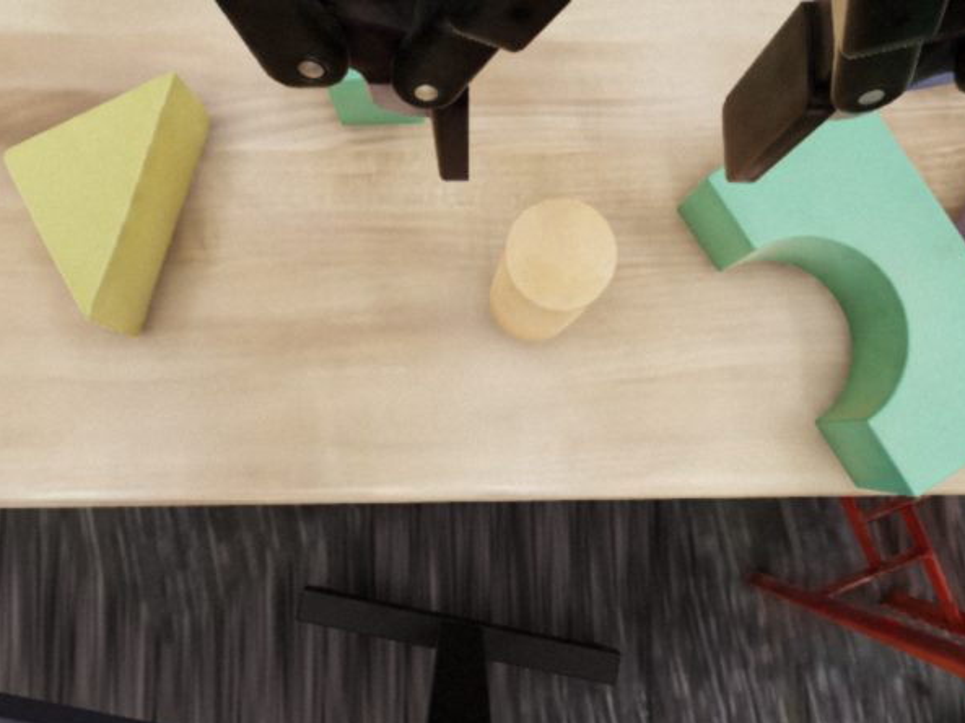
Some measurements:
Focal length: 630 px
What distance along the pointing axis separates the jaws from the beige wooden cylinder block located at (x=534, y=298)? Use a full sentence.
In the pointing direction, the distance still to close between the jaws and the beige wooden cylinder block located at (x=534, y=298) is 46 mm.
What does the arm have to do, in the gripper's frame, to bring its fingertips to the spot at pixel (x=137, y=414)? Use a full sentence.
Your fingertips get to the spot at pixel (x=137, y=414) if you move the hand 176 mm left, 61 mm down and 125 mm forward.
Determine the axial distance between the fingertips and the yellow triangle block located at (x=91, y=166). Use a full sentence.
The forward offset of the yellow triangle block located at (x=91, y=166) from the gripper's fingertips along the gripper's pointing direction is 83 mm.
Exercise: find the lateral displacement from the fingertips to the beige wooden cylinder block located at (x=534, y=298). Use a full sentence.
The left-right offset of the beige wooden cylinder block located at (x=534, y=298) with respect to the end effector is 10 mm left.
